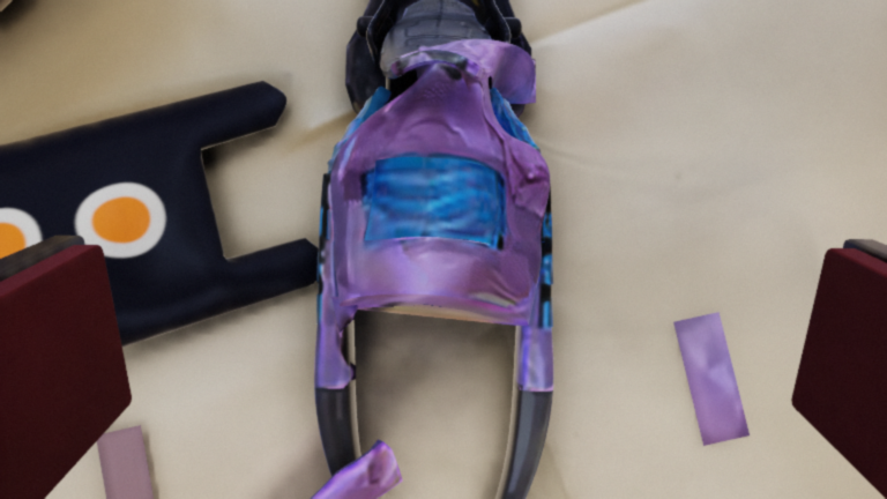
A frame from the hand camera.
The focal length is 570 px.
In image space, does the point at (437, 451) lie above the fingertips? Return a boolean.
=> False
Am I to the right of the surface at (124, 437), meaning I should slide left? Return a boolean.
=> True
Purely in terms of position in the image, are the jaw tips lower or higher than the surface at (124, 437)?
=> Higher
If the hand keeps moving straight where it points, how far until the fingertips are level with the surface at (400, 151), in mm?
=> Roughly 68 millimeters
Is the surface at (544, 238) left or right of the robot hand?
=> Right
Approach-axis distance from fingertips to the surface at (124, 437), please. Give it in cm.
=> Roughly 7.8 centimeters
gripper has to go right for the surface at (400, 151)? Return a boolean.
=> False
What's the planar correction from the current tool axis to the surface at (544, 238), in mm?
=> 25 millimeters to the right; 13 millimeters down
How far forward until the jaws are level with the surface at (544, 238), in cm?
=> Roughly 8.0 centimeters
